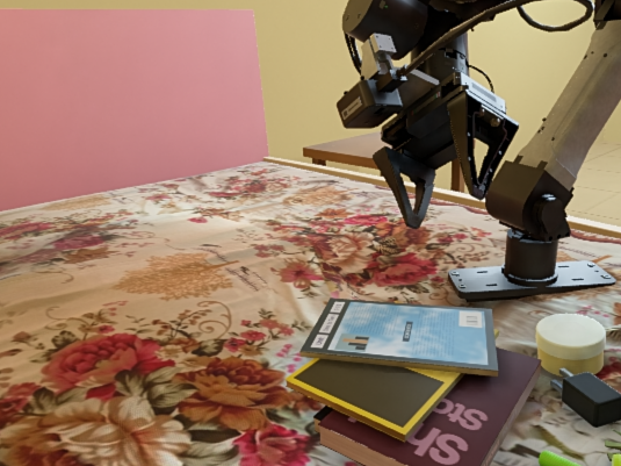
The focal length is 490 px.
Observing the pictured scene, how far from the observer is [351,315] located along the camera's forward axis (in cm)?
51.8

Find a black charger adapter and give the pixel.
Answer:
(601, 409)

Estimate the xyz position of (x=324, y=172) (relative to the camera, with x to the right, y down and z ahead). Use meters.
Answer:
(0.040, -0.161, 1.334)

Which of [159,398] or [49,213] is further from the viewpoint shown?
[49,213]

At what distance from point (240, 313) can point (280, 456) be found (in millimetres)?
231

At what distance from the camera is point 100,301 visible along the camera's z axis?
0.623 m

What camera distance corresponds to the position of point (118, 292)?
0.642m

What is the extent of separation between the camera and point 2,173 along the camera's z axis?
1.130 meters

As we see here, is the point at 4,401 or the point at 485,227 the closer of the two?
the point at 4,401

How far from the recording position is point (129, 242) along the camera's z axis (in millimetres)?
822

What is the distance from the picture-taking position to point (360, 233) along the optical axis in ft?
2.836

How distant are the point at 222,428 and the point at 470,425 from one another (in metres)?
0.209

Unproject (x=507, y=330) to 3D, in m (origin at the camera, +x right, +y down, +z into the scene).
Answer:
(0.228, 0.112, 0.554)

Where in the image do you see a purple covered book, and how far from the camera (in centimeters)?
[462, 416], 37.5 centimeters

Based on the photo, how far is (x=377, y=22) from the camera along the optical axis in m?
0.440

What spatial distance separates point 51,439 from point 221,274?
1.052 ft

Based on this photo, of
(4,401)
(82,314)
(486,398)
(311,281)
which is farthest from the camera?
(311,281)

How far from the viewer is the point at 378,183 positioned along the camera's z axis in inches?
46.49

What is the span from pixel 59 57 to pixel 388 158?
991 mm

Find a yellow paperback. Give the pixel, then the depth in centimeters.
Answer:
[410, 392], 39.7 centimeters
